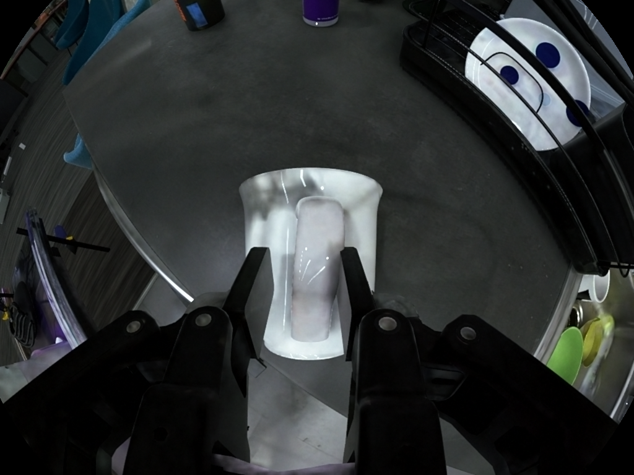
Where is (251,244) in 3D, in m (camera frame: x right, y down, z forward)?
(-0.035, 0.004, 0.128)

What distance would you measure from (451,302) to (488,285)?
1.86 inches

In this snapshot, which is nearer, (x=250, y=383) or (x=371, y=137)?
(x=371, y=137)

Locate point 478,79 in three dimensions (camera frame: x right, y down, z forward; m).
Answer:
(0.168, -0.165, 0.179)

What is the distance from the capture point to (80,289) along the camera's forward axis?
1.017m

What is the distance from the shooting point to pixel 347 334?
0.212ft

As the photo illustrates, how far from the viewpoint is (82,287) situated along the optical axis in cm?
102.0

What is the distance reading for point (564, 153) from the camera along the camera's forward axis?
126mm

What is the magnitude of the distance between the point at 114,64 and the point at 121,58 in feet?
0.052

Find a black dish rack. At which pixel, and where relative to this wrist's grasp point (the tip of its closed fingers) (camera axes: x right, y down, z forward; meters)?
[429, 60], offset (0.119, -0.190, 0.088)

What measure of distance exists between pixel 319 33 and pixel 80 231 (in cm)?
177.9

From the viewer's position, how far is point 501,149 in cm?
19.6

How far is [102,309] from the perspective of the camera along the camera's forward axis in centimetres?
100.5

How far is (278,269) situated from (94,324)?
1.381 ft

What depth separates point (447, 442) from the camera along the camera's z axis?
0.166m

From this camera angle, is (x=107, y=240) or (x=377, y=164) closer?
(x=377, y=164)

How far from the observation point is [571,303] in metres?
0.184

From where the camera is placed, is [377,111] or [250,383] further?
[250,383]
